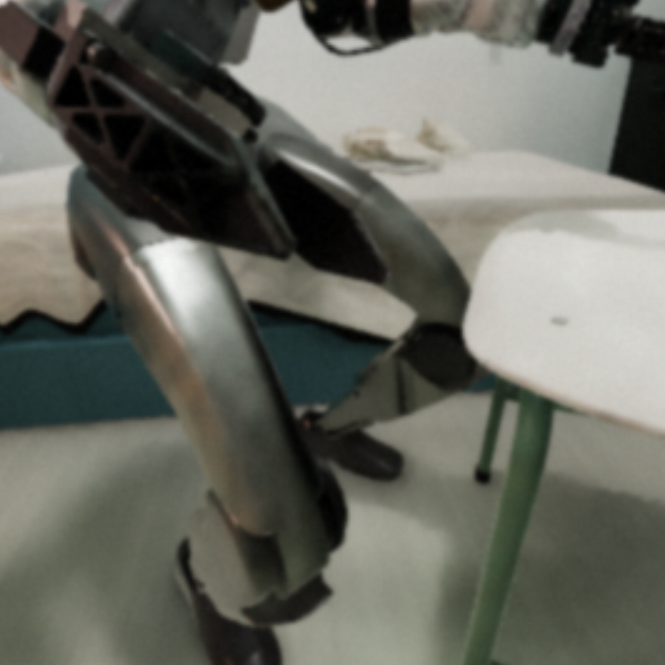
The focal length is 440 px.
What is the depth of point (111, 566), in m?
0.609
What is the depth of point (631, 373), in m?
0.222
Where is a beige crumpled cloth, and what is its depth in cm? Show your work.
Location: (366, 146)
Endpoints: (343, 141), (467, 141)
Size in the image = 467 - 343 = 124 px
Actual size ≈ 34.1 cm
Distance = focal length * actual size / size in the image = 440 * 34.1 / 124 = 121.0 cm
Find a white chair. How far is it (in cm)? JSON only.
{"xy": [631, 331], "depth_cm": 26.9}
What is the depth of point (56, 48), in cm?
15.9
